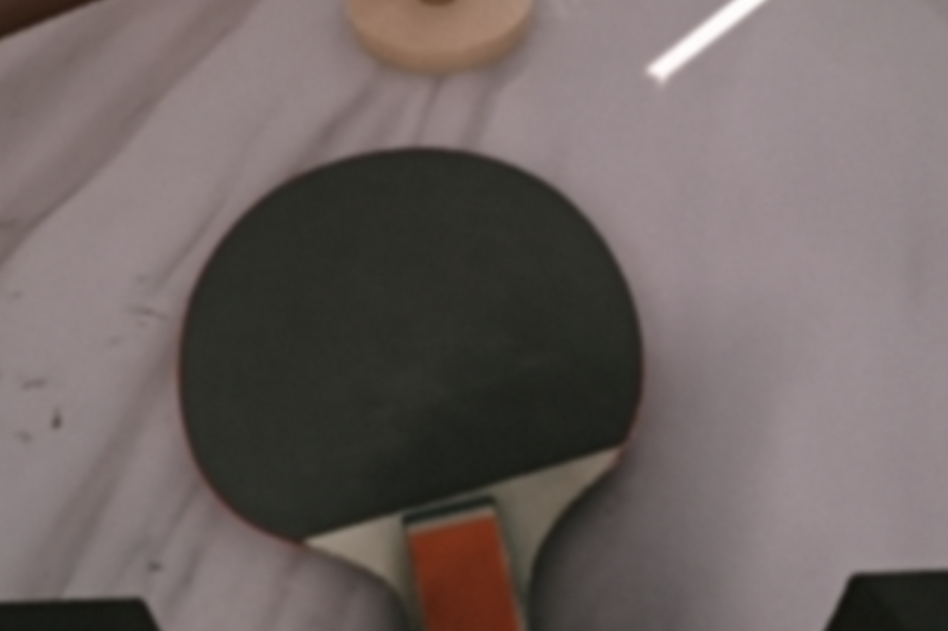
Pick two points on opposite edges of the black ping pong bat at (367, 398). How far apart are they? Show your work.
True size: about 13.9 cm
Endpoints: (179, 335), (601, 477)
Size in pixels = sqrt((601 - 179)^2 + (477 - 335)^2) = 445 px
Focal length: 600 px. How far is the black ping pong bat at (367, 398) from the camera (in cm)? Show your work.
Depth = focal length * true size / size in pixels = 600 * 13.9 / 445 = 18.7 cm
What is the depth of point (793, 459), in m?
0.180
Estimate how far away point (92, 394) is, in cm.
19.3
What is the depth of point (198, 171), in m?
0.246
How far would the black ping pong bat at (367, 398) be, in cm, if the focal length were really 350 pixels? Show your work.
Depth = focal length * true size / size in pixels = 350 * 13.9 / 445 = 10.9 cm
